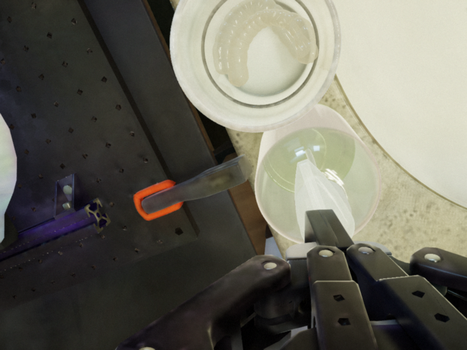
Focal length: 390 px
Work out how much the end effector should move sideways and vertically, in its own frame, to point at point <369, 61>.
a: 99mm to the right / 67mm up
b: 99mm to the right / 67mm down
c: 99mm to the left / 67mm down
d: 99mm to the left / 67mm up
a
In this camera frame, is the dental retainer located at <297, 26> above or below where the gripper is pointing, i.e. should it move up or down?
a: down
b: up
b
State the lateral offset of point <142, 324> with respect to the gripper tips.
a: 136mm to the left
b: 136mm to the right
a
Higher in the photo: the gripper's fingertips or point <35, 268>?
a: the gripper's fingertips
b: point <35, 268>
a
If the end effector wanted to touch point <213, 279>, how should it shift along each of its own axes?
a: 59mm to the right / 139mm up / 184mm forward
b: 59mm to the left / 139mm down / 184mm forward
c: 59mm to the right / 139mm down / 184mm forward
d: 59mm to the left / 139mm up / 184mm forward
b
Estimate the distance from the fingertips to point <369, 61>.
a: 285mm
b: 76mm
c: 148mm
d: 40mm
a
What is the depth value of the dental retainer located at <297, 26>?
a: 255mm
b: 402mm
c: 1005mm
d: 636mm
a
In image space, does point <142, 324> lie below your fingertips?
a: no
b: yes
b
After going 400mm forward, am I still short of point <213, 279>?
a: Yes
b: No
b
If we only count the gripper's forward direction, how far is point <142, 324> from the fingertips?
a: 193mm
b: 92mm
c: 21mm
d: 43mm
a
